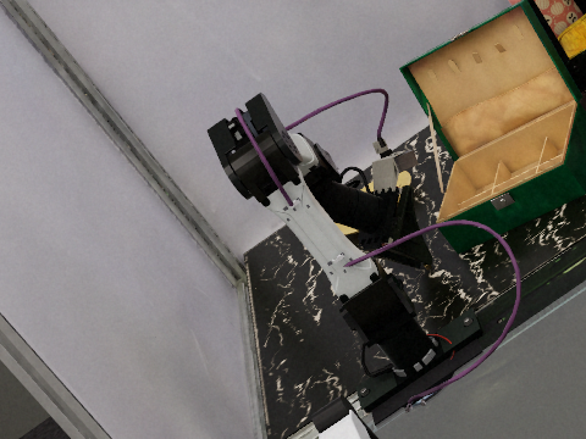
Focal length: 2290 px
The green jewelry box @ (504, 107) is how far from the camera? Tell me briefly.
3.46 meters, roughly.
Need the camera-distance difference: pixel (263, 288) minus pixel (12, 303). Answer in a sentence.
The gap is 0.90 meters.
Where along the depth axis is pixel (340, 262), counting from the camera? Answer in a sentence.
I'd say 3.10 meters.
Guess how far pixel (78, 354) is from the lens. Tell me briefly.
2.97 meters, roughly.
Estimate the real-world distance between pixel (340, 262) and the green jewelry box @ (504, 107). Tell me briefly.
roughly 0.49 meters
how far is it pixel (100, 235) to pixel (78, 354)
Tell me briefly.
Looks like 0.47 meters.
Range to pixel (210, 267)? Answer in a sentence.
The camera is 3.91 meters from pixel (210, 267).
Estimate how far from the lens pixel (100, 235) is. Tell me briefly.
3.42 meters or so.
